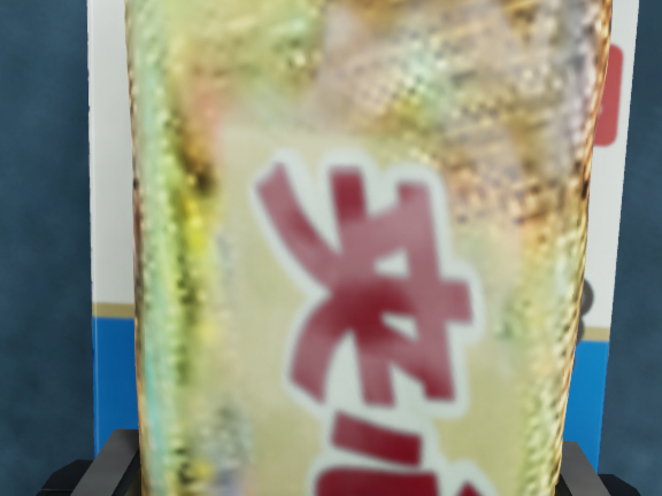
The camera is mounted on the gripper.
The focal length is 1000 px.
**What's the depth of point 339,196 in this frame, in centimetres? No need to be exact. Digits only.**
12

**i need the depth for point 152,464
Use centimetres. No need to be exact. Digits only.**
13

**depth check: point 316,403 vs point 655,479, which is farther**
point 655,479

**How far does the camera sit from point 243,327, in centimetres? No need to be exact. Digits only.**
12

